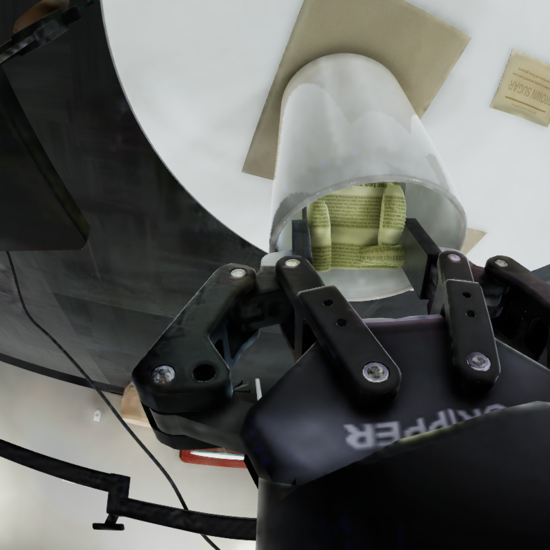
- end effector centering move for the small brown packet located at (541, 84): right: 16 cm, up: 9 cm
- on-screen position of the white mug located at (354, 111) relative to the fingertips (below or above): above
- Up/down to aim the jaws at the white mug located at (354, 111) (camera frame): up
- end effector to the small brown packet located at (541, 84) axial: 8 cm
